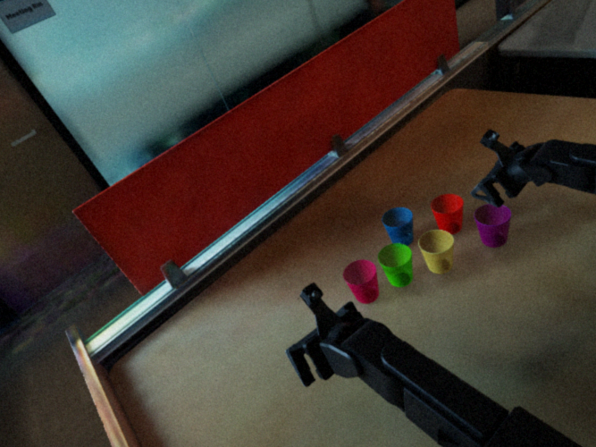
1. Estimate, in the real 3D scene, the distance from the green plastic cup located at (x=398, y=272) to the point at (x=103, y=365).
81.8 centimetres
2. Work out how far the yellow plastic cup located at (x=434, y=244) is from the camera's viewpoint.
98.5 centimetres
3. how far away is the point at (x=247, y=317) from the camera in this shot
106.8 centimetres
